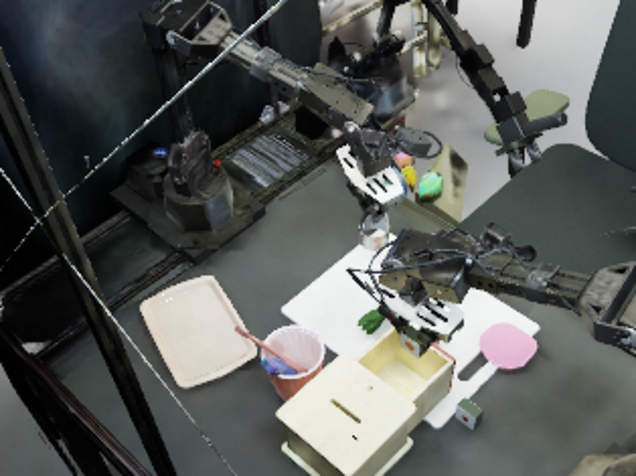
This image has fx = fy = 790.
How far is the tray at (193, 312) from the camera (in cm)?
142.2
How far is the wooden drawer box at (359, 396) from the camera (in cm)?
124.9
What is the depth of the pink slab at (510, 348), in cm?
136.3
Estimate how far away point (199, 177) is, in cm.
145.5
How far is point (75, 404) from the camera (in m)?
1.316
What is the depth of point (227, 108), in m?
1.717
